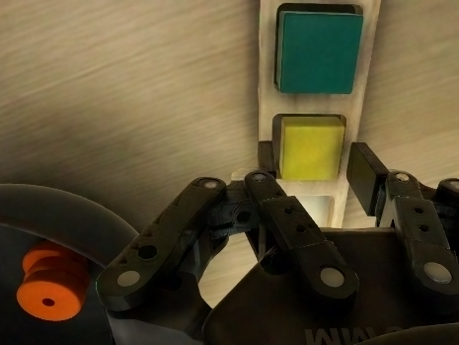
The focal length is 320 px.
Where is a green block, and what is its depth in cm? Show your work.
Position in the image: (323, 67)
Endpoints: (277, 51), (358, 54)
Apparent span = √((358 − 277)² + (54 − 51)²) = 81 px
Real span ≈ 3.7 cm
Distance = focal length × real span / apparent span = 320 × 3.7 / 81 = 14.6 cm
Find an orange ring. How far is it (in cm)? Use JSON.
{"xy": [38, 298], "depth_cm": 19.7}
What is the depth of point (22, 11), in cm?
15.3
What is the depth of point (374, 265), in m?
0.087
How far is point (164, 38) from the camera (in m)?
0.161
